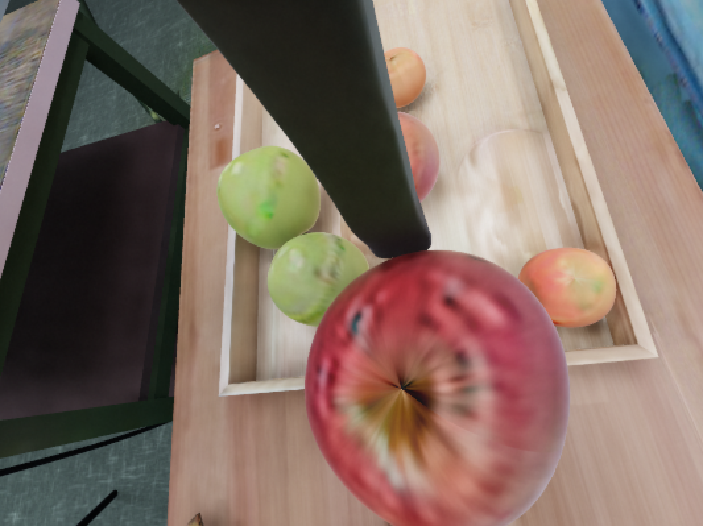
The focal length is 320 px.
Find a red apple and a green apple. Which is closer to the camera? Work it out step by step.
Red apple: at (397, 414), depth: about 7.3 cm
Green apple: at (268, 190), depth: about 23.3 cm
Compare the depths: 7.3 < 23.3
Closer to the camera: red apple
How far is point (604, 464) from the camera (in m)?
0.197
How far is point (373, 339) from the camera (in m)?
0.076
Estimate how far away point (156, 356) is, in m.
0.425
